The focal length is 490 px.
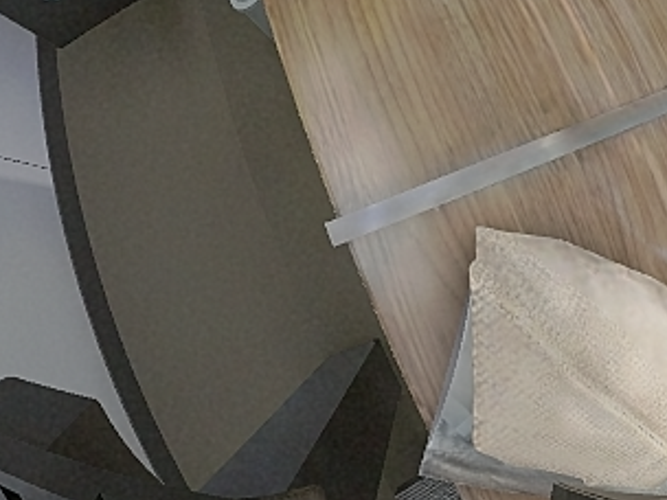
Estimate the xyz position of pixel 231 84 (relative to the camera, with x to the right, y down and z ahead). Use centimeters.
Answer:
(-29.2, -43.9, 126.4)

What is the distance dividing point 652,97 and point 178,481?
145.5 cm

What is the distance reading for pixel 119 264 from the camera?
134.0cm

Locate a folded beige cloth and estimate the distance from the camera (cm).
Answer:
[604, 400], 24.5 cm

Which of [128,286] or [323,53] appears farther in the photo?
[128,286]

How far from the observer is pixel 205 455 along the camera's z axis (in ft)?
4.260

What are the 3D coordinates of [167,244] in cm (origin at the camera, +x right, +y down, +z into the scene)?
(-46.1, -0.5, 130.5)

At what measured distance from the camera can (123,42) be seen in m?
1.343

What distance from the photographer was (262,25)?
103.5 centimetres

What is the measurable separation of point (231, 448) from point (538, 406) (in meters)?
1.197

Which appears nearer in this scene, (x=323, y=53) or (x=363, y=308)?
(x=323, y=53)

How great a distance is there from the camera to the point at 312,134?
32.5 centimetres

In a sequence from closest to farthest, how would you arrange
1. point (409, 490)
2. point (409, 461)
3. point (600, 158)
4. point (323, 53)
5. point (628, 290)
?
point (628, 290) < point (600, 158) < point (323, 53) < point (409, 490) < point (409, 461)

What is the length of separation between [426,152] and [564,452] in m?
0.212

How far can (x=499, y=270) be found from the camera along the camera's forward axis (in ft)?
0.912

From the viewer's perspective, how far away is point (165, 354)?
4.309 feet

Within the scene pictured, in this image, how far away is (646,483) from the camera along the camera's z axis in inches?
9.68

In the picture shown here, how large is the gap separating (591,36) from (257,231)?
1.041 meters
